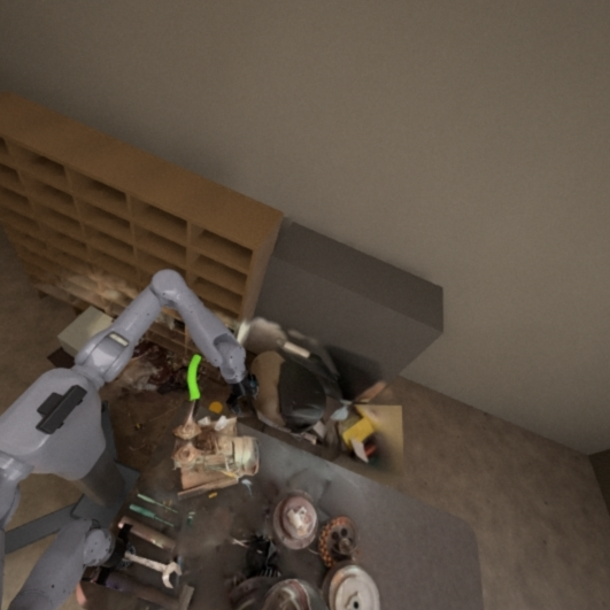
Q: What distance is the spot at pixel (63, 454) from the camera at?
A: 80.5 cm, roughly.
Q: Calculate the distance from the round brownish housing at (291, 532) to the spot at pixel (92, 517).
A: Close to 105.6 cm.
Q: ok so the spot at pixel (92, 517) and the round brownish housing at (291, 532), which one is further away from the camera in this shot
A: The spot at pixel (92, 517), it's more distant.
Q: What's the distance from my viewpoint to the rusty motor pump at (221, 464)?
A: Estimated at 113.7 cm.
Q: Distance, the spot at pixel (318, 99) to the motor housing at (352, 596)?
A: It's about 201.5 cm.
